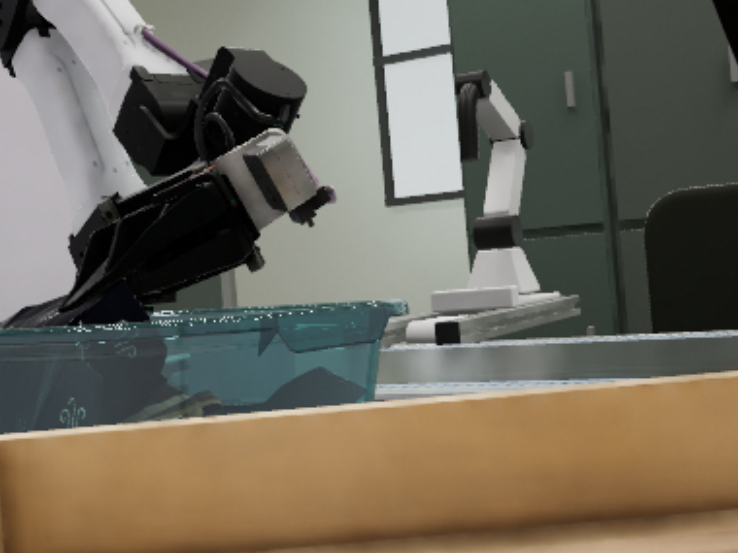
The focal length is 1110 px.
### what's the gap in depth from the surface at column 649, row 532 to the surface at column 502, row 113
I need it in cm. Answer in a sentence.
Seen from the camera, the surface at column 502, row 113 lies further off than the surface at column 649, row 532 by about 128.5 cm.

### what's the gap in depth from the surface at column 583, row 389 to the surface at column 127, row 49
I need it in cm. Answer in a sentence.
Seen from the camera, the surface at column 127, row 49 lies further off than the surface at column 583, row 389 by about 46.1 cm.

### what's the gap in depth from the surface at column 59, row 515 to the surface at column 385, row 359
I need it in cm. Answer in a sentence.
Seen from the camera, the surface at column 385, row 359 lies further off than the surface at column 59, row 515 by about 77.9 cm.

